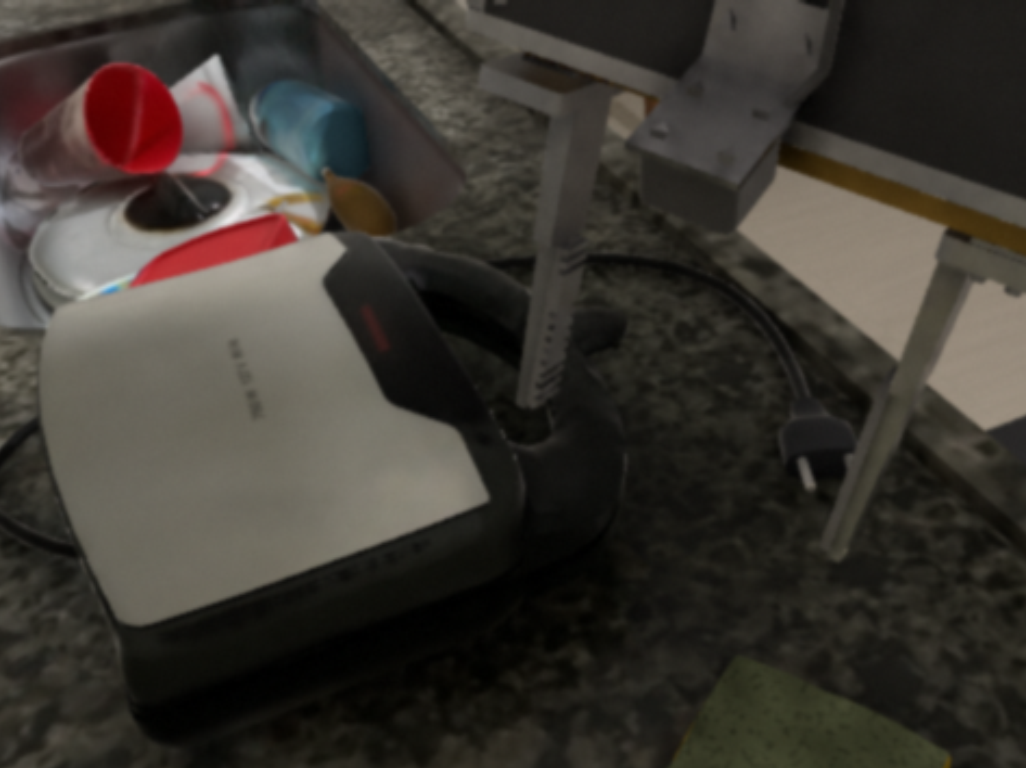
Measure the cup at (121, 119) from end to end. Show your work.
Real size ≈ 13.3 cm
Edges: (24, 132), (179, 112)
Size in pixels = sqrt((179 - 24)^2 + (132 - 112)^2) = 156 px
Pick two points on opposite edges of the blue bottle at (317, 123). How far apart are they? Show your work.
Real size ≈ 6.3 cm
Edges: (296, 166), (332, 95)
Size in pixels = sqrt((332 - 296)^2 + (166 - 95)^2) = 80 px
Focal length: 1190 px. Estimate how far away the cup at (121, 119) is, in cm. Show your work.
Distance = focal length * real size / size in pixels = 1190 * 13.3 / 156 = 101.5 cm
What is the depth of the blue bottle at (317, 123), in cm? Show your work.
Distance = focal length * real size / size in pixels = 1190 * 6.3 / 80 = 93.7 cm
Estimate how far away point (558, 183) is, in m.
0.32
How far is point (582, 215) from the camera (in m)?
0.34
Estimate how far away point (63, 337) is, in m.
0.48
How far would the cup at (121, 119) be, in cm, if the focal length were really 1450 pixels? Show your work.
Distance = focal length * real size / size in pixels = 1450 * 13.3 / 156 = 123.6 cm
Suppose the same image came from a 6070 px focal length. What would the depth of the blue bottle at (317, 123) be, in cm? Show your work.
Distance = focal length * real size / size in pixels = 6070 * 6.3 / 80 = 478.0 cm
